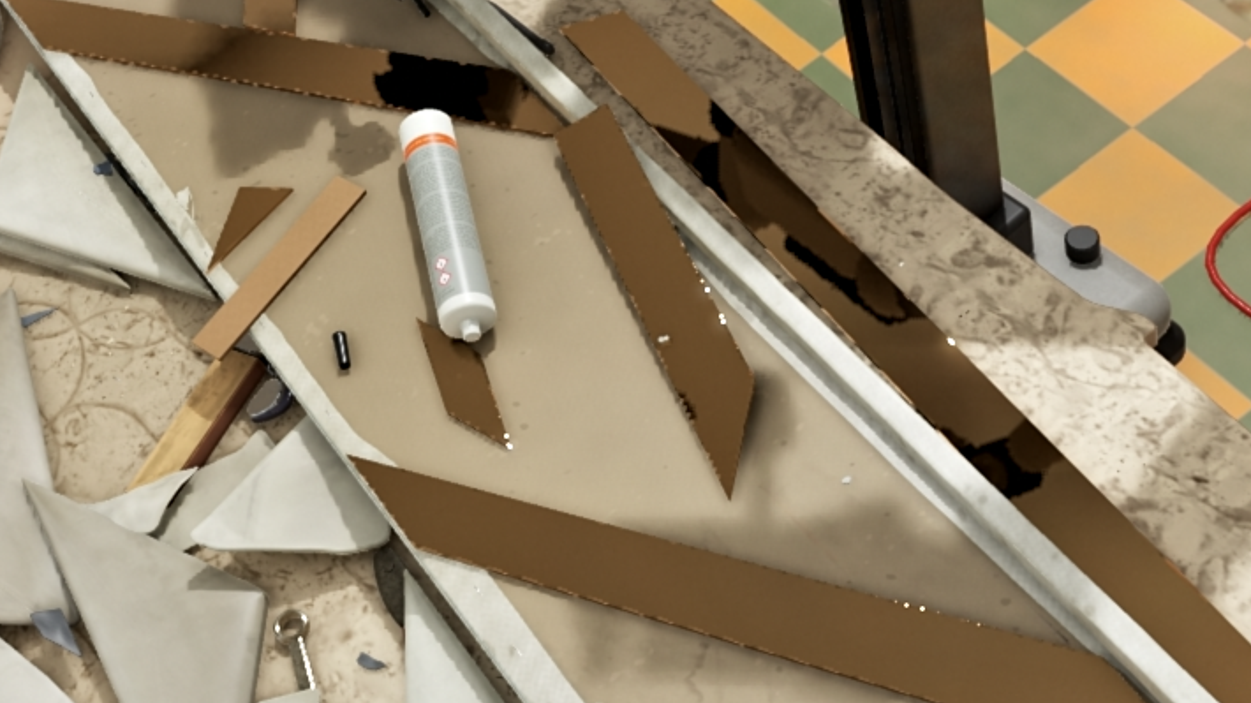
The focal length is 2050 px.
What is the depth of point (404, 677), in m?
1.619
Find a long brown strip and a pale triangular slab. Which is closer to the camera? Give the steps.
Long brown strip: pixel (527, 541), depth ≈ 157.6 cm
Pale triangular slab: pixel (64, 214), depth ≈ 197.7 cm
Depths: 157.6 < 197.7
Answer: long brown strip
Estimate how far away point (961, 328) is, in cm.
165.6
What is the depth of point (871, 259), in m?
1.720
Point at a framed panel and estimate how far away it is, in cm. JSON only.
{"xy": [564, 342], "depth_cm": 168.0}
